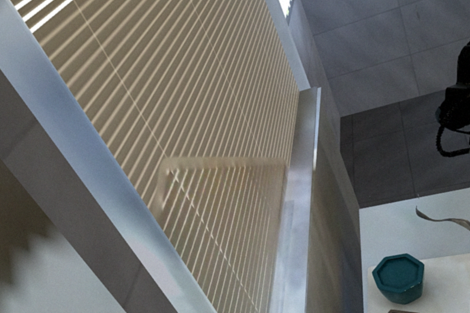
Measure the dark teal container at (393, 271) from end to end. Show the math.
Real span ≈ 11.2 cm
Edges: (395, 255), (404, 304)
Span in pixels = √((404 - 395)² + (304 - 255)²) = 50 px
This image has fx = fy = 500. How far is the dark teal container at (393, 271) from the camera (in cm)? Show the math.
Distance from the camera = focal length · real span / span in pixels = 500 · 11.2 / 50 = 112.0 cm
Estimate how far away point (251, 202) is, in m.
1.12
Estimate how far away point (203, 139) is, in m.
0.95
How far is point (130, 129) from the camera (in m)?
0.72
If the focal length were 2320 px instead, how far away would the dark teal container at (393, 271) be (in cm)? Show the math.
Distance from the camera = focal length · real span / span in pixels = 2320 · 11.2 / 50 = 519.7 cm
